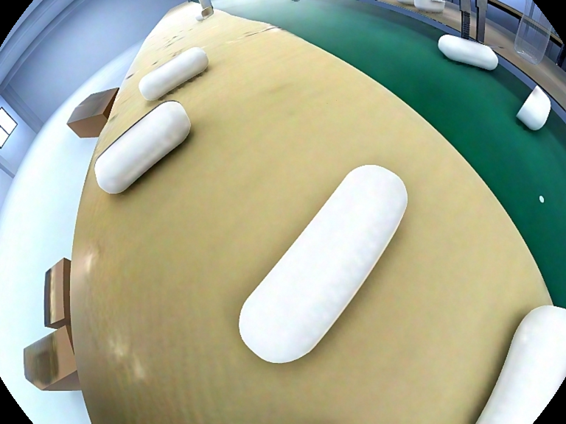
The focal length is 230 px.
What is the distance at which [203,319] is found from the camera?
4.46 inches

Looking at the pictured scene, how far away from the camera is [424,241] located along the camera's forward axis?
0.11 meters

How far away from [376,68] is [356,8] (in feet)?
1.27

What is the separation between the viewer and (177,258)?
13.5cm

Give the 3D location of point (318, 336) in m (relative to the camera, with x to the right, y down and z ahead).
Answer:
(0.013, 0.047, 0.076)

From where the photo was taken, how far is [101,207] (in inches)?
7.06

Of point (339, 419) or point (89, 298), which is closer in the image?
point (339, 419)

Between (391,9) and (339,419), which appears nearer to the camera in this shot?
(339,419)

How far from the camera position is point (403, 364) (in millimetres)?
82

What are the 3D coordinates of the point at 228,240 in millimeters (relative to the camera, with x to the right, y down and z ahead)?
(-33, 17, 134)

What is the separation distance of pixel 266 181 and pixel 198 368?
0.12m

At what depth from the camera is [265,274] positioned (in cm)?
12.0

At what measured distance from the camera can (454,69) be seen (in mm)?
210

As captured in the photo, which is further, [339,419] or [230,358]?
[230,358]

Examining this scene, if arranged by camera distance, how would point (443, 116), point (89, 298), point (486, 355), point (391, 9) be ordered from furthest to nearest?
point (391, 9) → point (443, 116) → point (89, 298) → point (486, 355)

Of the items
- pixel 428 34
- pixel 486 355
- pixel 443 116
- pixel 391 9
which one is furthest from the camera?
pixel 391 9

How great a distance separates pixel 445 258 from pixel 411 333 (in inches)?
1.80

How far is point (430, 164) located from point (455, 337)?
0.362 feet

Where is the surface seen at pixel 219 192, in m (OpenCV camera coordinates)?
(-0.044, -0.014, 0.152)

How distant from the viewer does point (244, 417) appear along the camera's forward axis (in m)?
0.08

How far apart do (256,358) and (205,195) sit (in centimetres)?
11.1

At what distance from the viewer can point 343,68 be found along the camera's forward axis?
202mm

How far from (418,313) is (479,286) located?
0.04m
